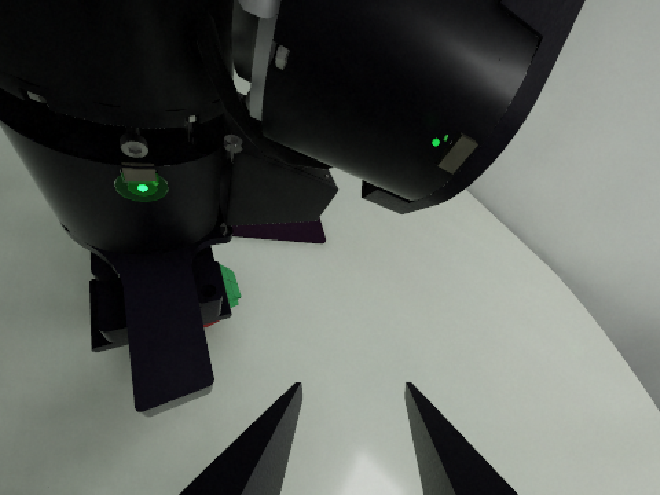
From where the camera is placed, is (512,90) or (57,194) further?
(57,194)

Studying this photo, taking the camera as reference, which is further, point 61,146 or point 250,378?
point 250,378

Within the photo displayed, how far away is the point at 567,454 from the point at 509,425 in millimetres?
114

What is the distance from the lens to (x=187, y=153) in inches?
3.49

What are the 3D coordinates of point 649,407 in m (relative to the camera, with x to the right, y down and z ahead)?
(0.703, 0.352, 0.503)

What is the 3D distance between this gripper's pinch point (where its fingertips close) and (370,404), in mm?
182

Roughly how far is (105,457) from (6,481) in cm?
4.0

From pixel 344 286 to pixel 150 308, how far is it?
258mm

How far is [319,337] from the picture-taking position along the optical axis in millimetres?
292

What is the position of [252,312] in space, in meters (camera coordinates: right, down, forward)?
(-0.073, 0.065, 0.278)

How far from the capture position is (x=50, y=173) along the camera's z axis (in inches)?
3.24

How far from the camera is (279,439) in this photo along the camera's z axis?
96mm

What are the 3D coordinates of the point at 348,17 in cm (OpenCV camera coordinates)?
(0.4, -3.8, 4.4)

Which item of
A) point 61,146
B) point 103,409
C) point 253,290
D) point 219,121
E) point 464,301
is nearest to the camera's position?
point 61,146

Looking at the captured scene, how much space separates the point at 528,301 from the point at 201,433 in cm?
61.3

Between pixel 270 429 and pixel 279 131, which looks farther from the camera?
pixel 270 429

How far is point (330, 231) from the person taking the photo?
1.283 feet

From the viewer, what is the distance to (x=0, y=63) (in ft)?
0.20

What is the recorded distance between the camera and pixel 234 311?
272mm

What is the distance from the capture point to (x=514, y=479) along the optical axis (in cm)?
28.8

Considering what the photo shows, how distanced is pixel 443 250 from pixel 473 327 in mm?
151

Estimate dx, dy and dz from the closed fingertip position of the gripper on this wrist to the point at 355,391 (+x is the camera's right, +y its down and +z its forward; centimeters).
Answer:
(1.7, 8.3, 15.3)

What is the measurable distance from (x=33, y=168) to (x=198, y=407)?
199 mm

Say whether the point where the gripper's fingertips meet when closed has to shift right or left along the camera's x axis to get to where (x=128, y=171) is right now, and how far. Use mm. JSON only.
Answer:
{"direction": "left", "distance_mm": 65}

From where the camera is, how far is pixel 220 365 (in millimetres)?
242

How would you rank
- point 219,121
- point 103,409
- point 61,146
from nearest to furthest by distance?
point 61,146 < point 219,121 < point 103,409

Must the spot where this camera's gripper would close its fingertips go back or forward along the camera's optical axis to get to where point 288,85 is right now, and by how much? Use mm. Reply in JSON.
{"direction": "back", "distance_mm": 69}
